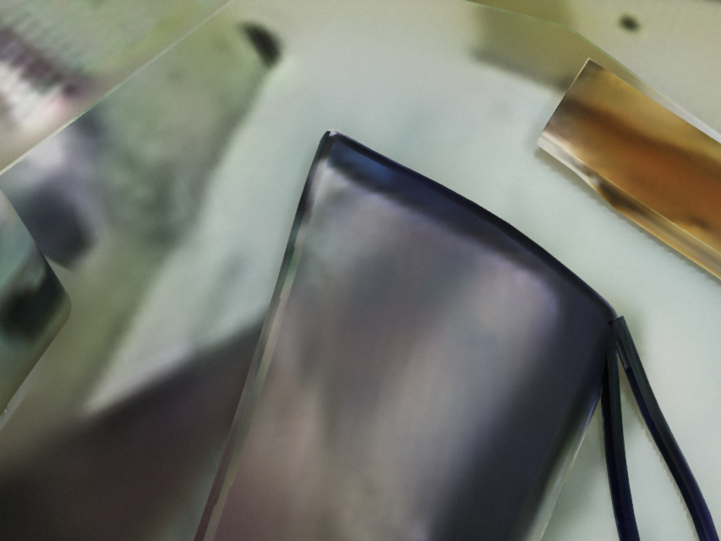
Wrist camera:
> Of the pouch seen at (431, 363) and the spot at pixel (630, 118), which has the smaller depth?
The pouch seen at (431, 363), it seems.
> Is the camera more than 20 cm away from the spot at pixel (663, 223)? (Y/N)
N
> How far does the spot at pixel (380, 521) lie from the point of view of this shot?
I'd estimate 12.7 cm.
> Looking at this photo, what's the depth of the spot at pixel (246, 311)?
Maybe 15.7 cm.
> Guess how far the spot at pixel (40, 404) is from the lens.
About 14.8 cm.
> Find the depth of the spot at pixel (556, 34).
It's roughly 20.6 cm from the lens.
